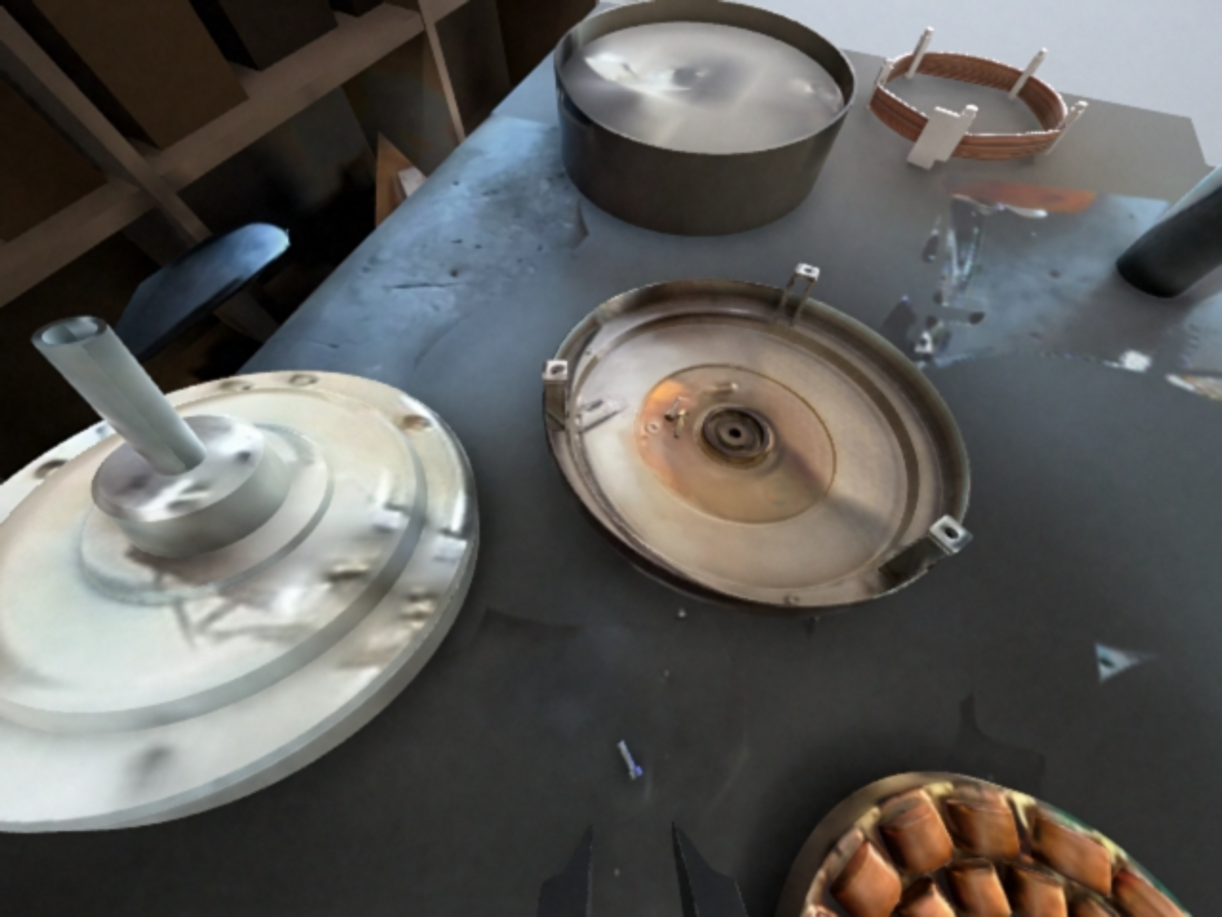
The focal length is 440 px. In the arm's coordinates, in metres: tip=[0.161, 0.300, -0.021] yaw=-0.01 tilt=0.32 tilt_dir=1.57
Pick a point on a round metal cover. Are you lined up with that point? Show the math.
Round metal cover: pixel (829, 522)
Going straight down, the gripper lands at: (629, 800)
Gap right in the picture ≈ 0.099 m
Gap up in the picture ≈ 0.114 m
Picture right, in the arm's axes = (cos(yaw), sin(yaw)) = (cos(-0.01), sin(-0.01)) = (1.000, -0.010)
Picture up, in the arm's axes = (-sin(yaw), cos(yaw)) = (0.010, 1.000)
Move = gap right · picture right + gap up · picture up = 0.099 · (1.000, -0.010) + 0.114 · (0.010, 1.000) = (0.100, 0.113) m
Target = tip + move = (0.161, 0.300) + (0.100, 0.113) = (0.261, 0.413) m
Length of the move = √(0.100² + 0.113²) = 0.151 m
Lined up (within 0.02 m)? 0.151 ≥ 0.02, so no
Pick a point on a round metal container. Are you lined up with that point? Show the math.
Round metal container: pixel (653, 151)
Going straight down, the gripper lands at: (629, 800)
Gap right in the picture ≈ 0.020 m
Gap up in the picture ≈ 0.351 m
Picture right, in the arm's axes = (cos(yaw), sin(yaw)) = (cos(-0.01), sin(-0.01)) = (1.000, -0.010)
Picture up, in the arm's axes = (-sin(yaw), cos(yaw)) = (0.010, 1.000)
Move = gap right · picture right + gap up · picture up = 0.020 · (1.000, -0.010) + 0.351 · (0.010, 1.000) = (0.024, 0.351) m
Target = tip + move = (0.161, 0.300) + (0.024, 0.351) = (0.185, 0.651) m
Length of the move = √(0.024² + 0.351²) = 0.352 m
Lined up (within 0.02 m)? 0.352 ≥ 0.02, so no
